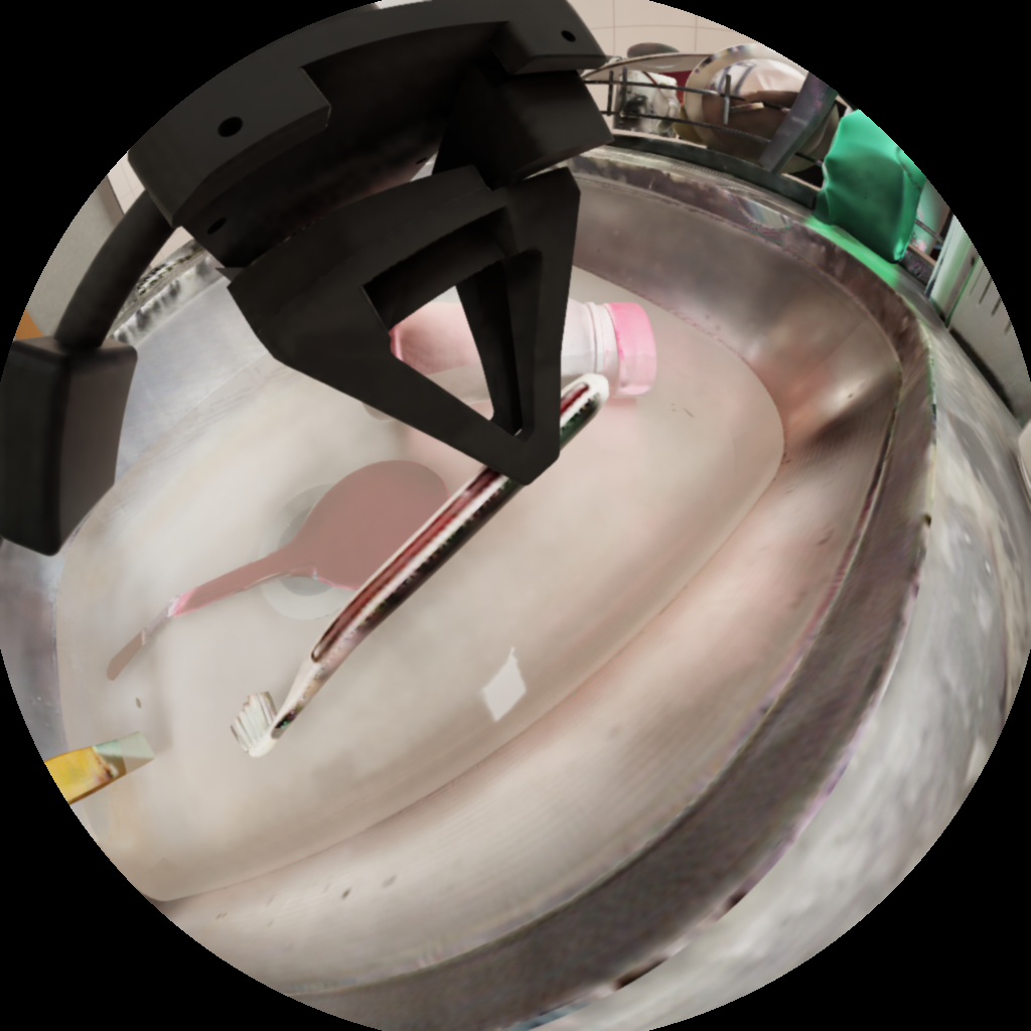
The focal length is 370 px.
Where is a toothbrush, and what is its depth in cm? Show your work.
Location: (339, 642)
Opposite edges: (370, 577), (399, 607)
Apparent size = sqrt((399 - 370)**2 + (607 - 577)**2) = 42 px
Physical size ~ 1.2 cm
Depth = focal length * physical size / apparent size = 370 * 1.2 / 42 = 10.6 cm
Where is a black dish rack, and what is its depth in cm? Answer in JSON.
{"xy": [724, 162], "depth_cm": 18.1}
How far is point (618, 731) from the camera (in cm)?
6.3
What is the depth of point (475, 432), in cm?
8.3
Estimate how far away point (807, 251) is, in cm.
11.6
